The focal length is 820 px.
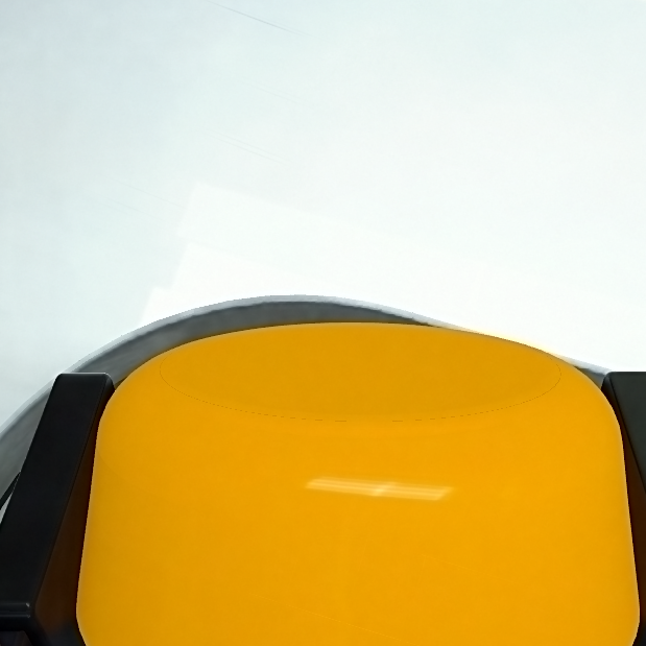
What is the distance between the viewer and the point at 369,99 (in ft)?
0.580

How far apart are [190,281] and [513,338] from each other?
0.215 feet

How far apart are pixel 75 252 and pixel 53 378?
26 millimetres

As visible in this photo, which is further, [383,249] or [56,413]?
[383,249]

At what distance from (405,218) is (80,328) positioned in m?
0.069

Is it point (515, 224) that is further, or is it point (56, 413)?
point (515, 224)

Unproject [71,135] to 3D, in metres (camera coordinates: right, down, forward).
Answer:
(-0.053, -0.040, 0.176)

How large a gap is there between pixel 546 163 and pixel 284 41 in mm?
63

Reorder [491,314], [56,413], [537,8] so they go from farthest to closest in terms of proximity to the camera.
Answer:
[537,8], [491,314], [56,413]

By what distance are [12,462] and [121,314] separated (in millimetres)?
39

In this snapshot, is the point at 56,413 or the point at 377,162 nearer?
the point at 56,413

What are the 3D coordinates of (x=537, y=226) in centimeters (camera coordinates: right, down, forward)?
(4.4, -2.0, 16.7)

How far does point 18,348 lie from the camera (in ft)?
0.534

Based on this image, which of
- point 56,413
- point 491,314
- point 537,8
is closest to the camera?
point 56,413

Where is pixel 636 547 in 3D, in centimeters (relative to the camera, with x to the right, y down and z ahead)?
(4.0, 2.8, 10.2)

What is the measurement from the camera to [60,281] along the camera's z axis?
16.7 centimetres

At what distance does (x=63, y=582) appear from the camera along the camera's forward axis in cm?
9.8

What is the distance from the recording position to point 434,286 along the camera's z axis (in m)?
0.164

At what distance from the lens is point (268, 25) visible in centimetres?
18.3

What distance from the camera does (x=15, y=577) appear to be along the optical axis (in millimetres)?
92

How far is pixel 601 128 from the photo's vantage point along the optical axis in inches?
6.82

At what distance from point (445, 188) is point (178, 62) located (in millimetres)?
64

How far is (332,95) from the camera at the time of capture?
17.7cm
